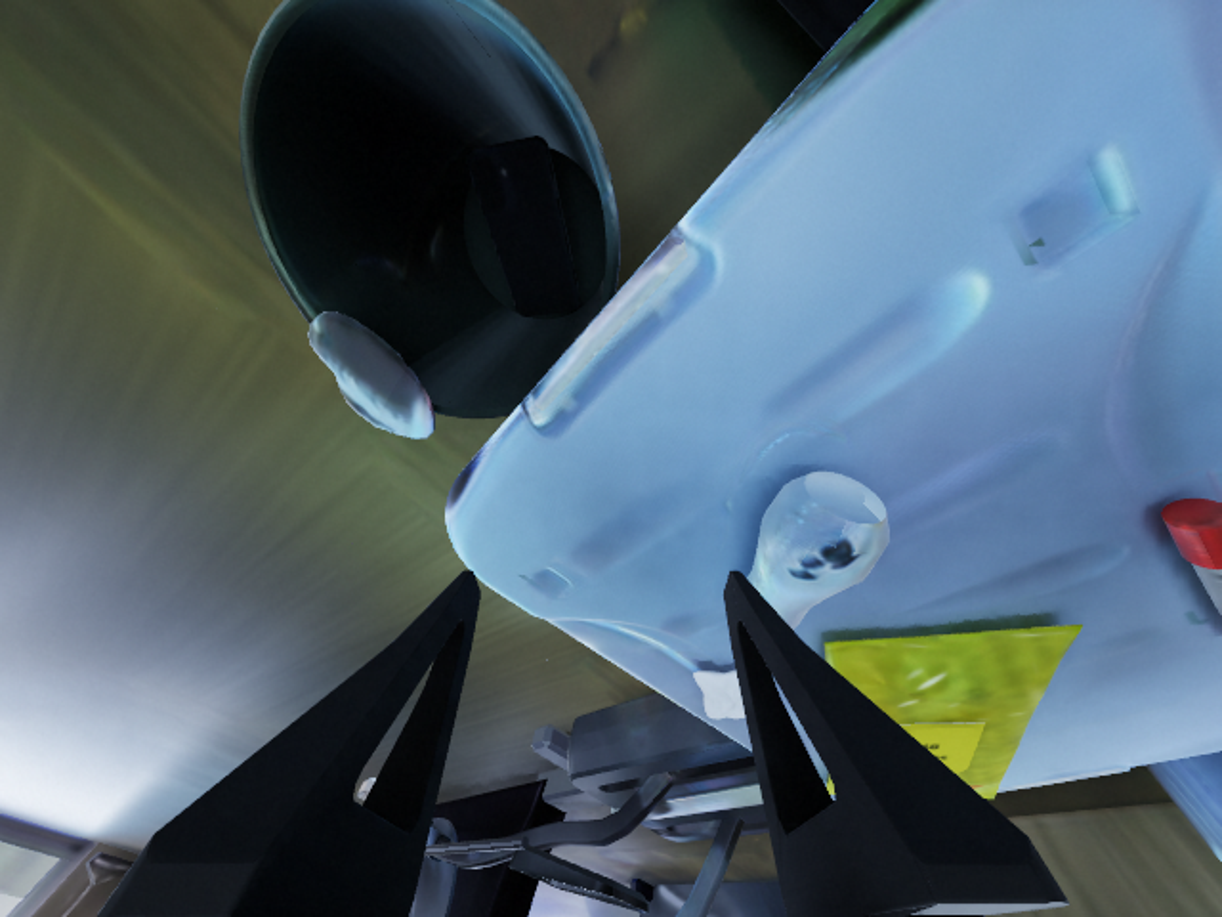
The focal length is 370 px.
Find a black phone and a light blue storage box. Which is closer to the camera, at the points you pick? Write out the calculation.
Black phone: at (495, 169), depth ≈ 38.1 cm
Light blue storage box: at (610, 316), depth ≈ 17.5 cm
Depths: 17.5 < 38.1
Closer: light blue storage box
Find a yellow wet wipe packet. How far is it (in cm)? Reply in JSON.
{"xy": [913, 682], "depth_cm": 26.3}
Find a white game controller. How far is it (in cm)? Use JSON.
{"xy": [827, 518], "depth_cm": 16.6}
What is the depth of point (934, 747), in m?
0.294
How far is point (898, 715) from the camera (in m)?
0.281
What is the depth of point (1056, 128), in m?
0.127
